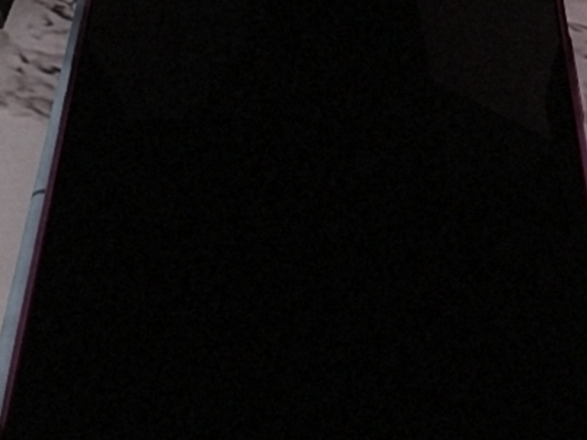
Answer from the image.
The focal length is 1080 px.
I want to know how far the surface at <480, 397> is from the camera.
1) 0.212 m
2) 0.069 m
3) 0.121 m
3
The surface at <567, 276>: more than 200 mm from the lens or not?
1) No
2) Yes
1
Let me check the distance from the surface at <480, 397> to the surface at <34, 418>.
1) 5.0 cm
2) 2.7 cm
1
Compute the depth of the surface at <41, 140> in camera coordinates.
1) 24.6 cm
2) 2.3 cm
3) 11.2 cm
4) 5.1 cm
1
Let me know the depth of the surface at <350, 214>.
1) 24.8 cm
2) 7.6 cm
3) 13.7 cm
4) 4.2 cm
3
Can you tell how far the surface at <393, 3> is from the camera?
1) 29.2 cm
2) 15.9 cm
2
